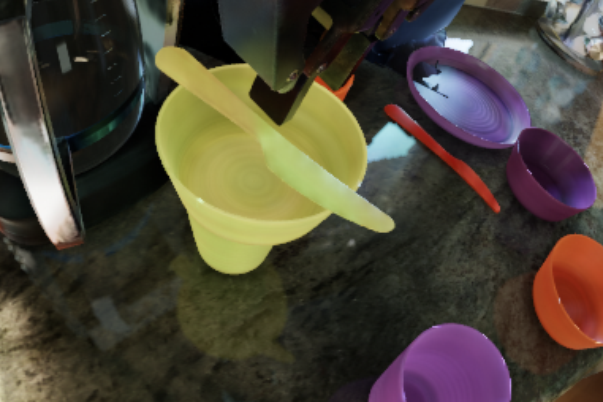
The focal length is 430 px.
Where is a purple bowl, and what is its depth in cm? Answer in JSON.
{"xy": [537, 171], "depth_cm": 49.4}
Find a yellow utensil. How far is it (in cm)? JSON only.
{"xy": [189, 76], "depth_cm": 23.0}
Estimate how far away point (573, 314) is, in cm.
38.5
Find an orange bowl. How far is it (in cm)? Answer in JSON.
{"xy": [584, 299], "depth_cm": 39.9}
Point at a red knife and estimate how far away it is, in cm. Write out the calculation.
Pixel: (439, 151)
Endpoints: (388, 104), (498, 204)
Size in the image = √((498 − 388)² + (204 − 104)²) = 149 px
Real size ≈ 16.6 cm
Distance = focal length × real size ÷ size in the image = 430 × 16.6 ÷ 149 = 47.9 cm
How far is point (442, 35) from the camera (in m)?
0.622
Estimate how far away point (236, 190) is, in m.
0.260
